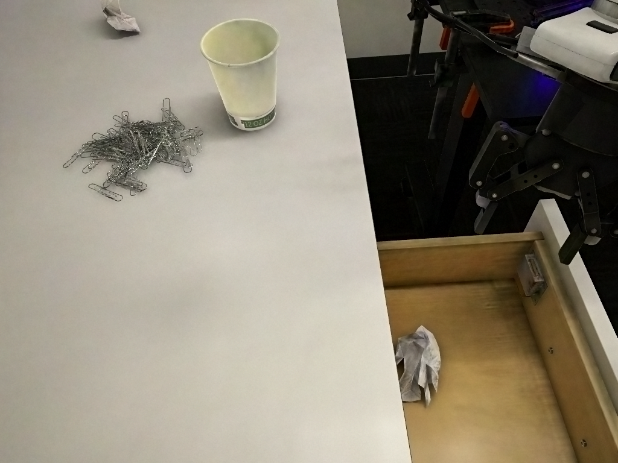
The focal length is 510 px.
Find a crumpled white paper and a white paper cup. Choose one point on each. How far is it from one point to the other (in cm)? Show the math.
Crumpled white paper: pixel (414, 349), depth ≈ 58.9 cm
White paper cup: pixel (240, 78), depth ≈ 55.7 cm
Offset in the image plane ≈ 36.1 cm
Depth offset = 58.9 - 55.7 = 3.2 cm
Distance = sqrt(offset in the image plane^2 + depth offset^2) = sqrt(36.1^2 + 3.2^2) = 36.2 cm
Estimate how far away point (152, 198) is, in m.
0.573
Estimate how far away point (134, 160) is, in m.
0.584
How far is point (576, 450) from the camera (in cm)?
54.3
